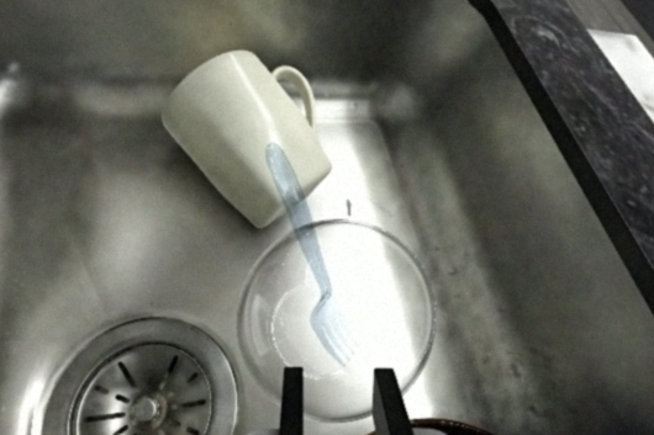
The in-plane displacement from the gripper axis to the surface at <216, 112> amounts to 7 centimetres left and 10 centimetres up.
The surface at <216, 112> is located 19 centimetres from the end effector's fingertips.
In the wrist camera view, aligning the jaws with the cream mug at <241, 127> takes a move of 6 centimetres left and 9 centimetres up.
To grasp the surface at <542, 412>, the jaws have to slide right.
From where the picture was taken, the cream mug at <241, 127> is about 26 centimetres away.
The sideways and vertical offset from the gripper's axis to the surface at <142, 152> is 15 centimetres left and 7 centimetres up.
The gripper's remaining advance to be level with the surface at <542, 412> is 11 centimetres.
